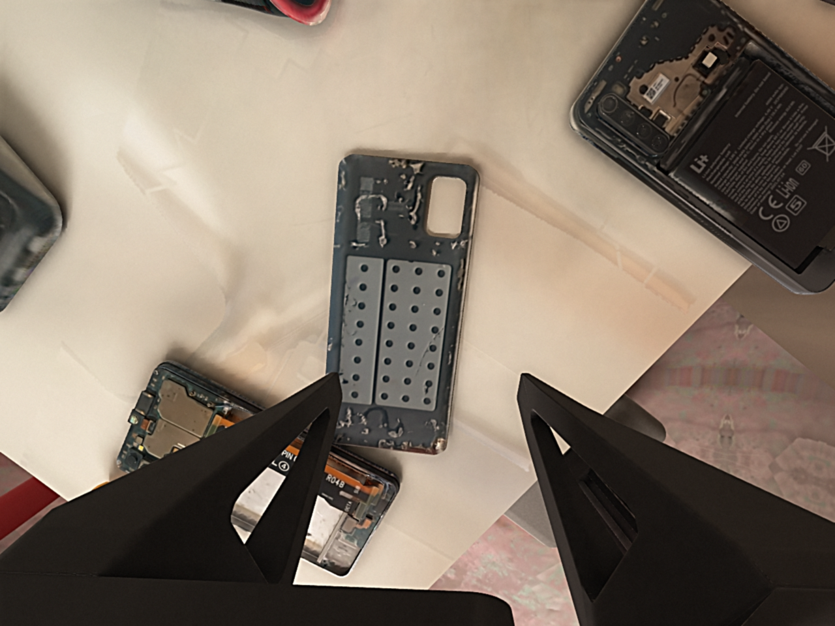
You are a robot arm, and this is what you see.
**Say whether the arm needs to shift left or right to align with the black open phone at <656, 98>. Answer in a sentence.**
Measured against the claw, the black open phone at <656, 98> lies right.

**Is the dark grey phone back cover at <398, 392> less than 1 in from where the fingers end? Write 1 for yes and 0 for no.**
0

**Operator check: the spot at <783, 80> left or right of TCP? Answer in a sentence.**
To center on the spot at <783, 80>, the arm must translate right.

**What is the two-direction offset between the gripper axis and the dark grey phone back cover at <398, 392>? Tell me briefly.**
It's 0.7 in to the left and 1.2 in down.

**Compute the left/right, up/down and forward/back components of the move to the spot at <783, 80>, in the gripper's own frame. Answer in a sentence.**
Shift 6.3 in to the right, 4.7 in up and 2.9 in forward.

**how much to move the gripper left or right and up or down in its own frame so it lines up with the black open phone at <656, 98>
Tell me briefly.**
You'd move 4.1 in to the right and 4.4 in up.

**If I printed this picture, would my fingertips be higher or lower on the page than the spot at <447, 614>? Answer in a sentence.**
The fingertips are higher in the picture.

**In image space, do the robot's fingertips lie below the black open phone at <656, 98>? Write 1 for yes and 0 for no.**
1.

